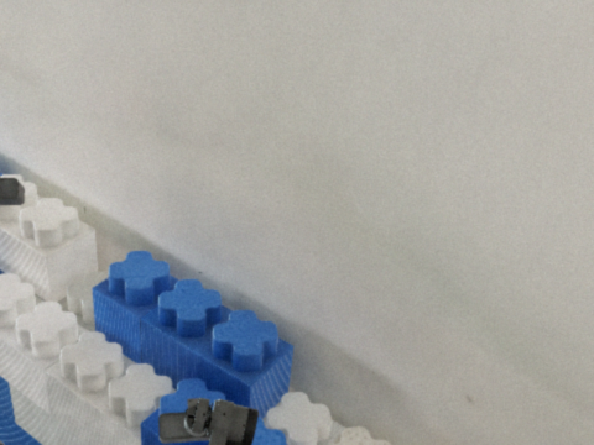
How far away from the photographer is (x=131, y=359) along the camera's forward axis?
1.871 meters

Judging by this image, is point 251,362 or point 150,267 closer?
point 251,362

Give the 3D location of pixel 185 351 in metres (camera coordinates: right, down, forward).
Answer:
(-0.236, 0.272, 1.725)

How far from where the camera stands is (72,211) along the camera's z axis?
1.969 metres

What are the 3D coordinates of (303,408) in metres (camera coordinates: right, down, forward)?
(0.014, 0.394, 1.738)

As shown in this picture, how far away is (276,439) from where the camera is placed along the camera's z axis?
159.1 centimetres

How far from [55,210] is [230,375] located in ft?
2.090

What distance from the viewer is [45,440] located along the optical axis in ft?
6.560

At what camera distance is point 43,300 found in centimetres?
200.3

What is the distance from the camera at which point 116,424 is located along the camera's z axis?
5.657ft

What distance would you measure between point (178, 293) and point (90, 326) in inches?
12.15

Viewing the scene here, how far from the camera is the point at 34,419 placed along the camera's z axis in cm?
198.2

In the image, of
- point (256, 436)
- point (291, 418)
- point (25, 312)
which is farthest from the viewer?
point (25, 312)

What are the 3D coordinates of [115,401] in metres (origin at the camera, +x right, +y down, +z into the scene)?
(-0.381, 0.376, 1.720)

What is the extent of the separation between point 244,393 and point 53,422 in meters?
0.540

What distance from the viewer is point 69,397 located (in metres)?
1.806

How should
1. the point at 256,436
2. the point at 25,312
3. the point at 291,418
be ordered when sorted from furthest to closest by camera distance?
the point at 25,312 → the point at 291,418 → the point at 256,436

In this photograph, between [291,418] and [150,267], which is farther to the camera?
[150,267]

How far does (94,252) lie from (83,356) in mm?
329

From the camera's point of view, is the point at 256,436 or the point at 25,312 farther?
the point at 25,312

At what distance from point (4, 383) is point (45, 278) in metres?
0.290

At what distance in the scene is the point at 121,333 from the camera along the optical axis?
184.6 centimetres

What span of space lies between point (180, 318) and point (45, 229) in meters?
0.436
